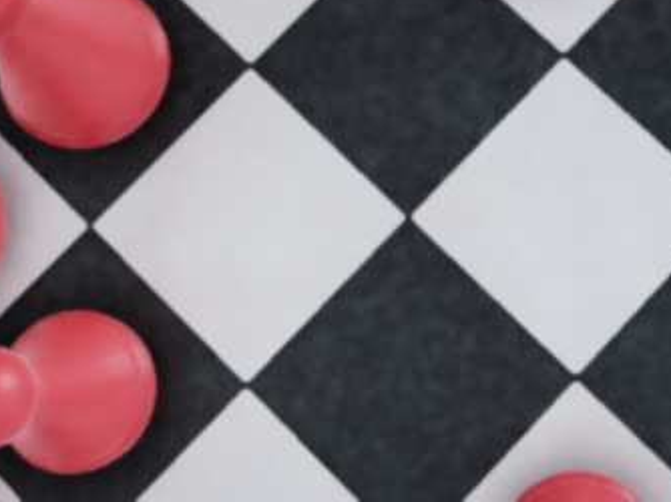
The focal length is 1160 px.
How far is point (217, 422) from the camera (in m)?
0.107
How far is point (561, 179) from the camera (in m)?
0.110
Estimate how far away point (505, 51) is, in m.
0.112
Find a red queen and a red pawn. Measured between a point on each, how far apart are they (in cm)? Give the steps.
Red queen: at (61, 81), depth ≈ 10.2 cm
Red pawn: at (109, 384), depth ≈ 10.2 cm
Offset in the image plane ≈ 2.7 cm
Depth offset = 10.2 − 10.2 = 0.0 cm
Straight-line distance = √(offset in the image plane² + depth offset²) = √(2.7² + 0.0²) = 2.7 cm
